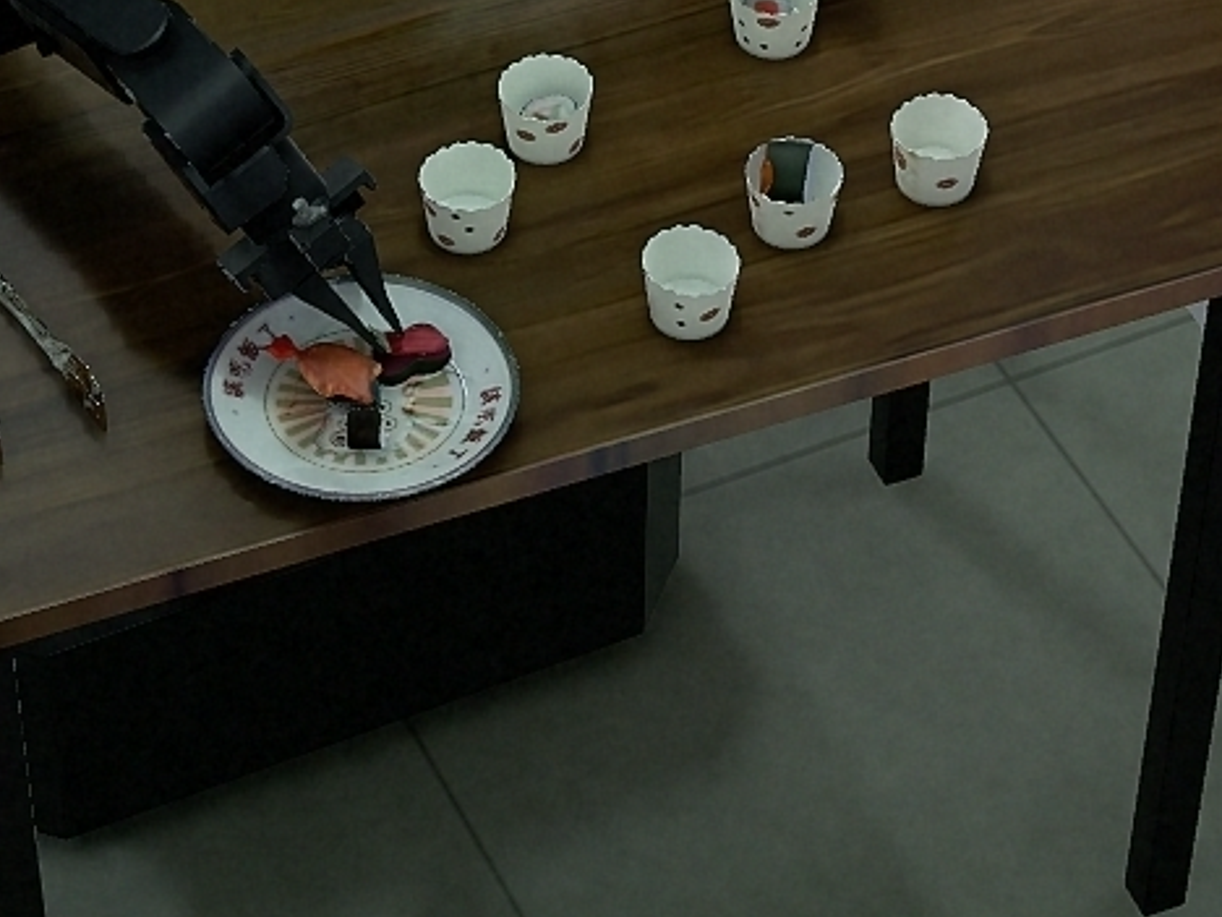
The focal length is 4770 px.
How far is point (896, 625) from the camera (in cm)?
375.9
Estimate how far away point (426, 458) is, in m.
2.857
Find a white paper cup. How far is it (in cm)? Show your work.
Location: (943, 160)
Edge pixels: (938, 94), (938, 205)
Apparent size = 205 - 94 = 111 px
True size ≈ 7.2 cm
Depth = focal length × true size / apparent size = 4770 × 7.2 / 111 = 309.4 cm
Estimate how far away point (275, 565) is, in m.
2.845
